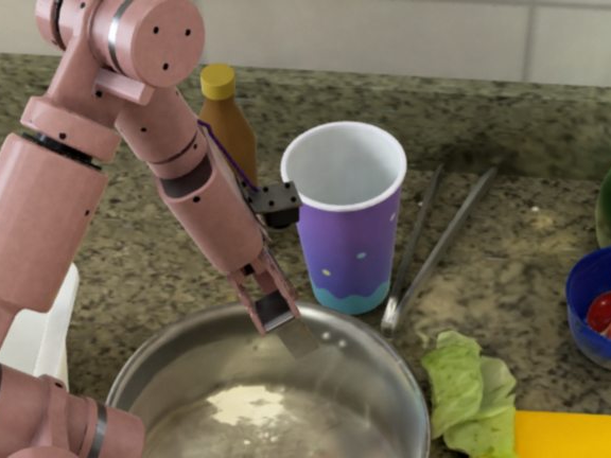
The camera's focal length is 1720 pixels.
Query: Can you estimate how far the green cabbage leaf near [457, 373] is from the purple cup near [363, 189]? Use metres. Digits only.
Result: 0.20
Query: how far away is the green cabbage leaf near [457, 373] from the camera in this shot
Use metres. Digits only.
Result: 1.42
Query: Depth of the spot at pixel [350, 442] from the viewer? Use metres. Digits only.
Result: 1.43
